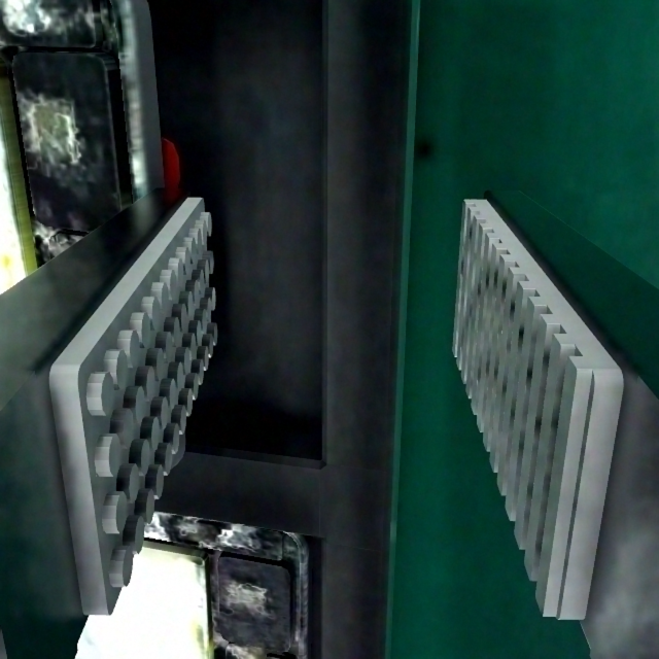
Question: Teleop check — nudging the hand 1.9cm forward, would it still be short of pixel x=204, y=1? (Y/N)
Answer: Y.

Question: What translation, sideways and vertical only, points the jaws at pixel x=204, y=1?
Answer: 2.2cm to the left, 3.5cm up.

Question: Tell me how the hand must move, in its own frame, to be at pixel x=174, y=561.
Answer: 3.5cm to the left, 7.8cm down, 3.7cm forward.

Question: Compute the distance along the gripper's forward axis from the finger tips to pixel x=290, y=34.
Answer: Approximately 3.9cm.

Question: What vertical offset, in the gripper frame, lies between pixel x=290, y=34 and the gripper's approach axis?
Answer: 3.0cm up.

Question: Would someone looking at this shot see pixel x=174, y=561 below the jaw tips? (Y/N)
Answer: Y.

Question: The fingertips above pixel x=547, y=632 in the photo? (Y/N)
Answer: Y.

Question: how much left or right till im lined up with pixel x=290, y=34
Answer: 0.8cm to the left.

